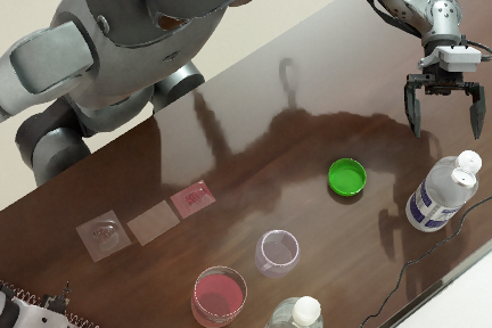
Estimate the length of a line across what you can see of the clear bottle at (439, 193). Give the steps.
Physical size ≈ 6.5 cm
Endpoints: (422, 181), (459, 209)
Size in the image = √((459 − 422)² + (209 − 181)²) = 46 px
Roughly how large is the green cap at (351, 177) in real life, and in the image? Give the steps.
Physical size ≈ 5.7 cm
Endpoints: (328, 177), (365, 177)
Size in the image = 365 − 328 = 37 px
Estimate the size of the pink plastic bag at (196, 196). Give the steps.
Physical size ≈ 5.5 cm
Endpoints: (176, 208), (208, 190)
Size in the image = √((208 − 176)² + (208 − 190)²) = 37 px
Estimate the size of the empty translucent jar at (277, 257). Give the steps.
Physical size ≈ 6.8 cm
Endpoints: (277, 230), (277, 277)
Size in the image = 277 − 230 = 47 px
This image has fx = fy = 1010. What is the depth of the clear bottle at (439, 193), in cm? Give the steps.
Distance from the camera = focal length × physical size / size in the image = 1010 × 6.5 / 46 = 142.7 cm
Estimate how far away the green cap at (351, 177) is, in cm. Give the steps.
Distance from the camera = focal length × physical size / size in the image = 1010 × 5.7 / 37 = 155.6 cm
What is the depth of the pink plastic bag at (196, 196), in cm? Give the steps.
Distance from the camera = focal length × physical size / size in the image = 1010 × 5.5 / 37 = 150.1 cm
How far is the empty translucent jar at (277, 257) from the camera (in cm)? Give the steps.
Distance from the camera = focal length × physical size / size in the image = 1010 × 6.8 / 47 = 146.1 cm
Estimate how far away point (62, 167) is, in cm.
157.1
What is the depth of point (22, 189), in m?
2.261
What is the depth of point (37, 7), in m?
2.439
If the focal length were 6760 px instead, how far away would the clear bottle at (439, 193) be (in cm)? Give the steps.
Distance from the camera = focal length × physical size / size in the image = 6760 × 6.5 / 46 = 955.2 cm
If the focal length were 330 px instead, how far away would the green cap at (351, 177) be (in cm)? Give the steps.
Distance from the camera = focal length × physical size / size in the image = 330 × 5.7 / 37 = 50.8 cm
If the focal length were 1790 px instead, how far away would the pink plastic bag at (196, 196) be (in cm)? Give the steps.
Distance from the camera = focal length × physical size / size in the image = 1790 × 5.5 / 37 = 266.1 cm
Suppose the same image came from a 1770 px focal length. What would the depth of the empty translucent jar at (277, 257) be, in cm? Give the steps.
Distance from the camera = focal length × physical size / size in the image = 1770 × 6.8 / 47 = 256.1 cm
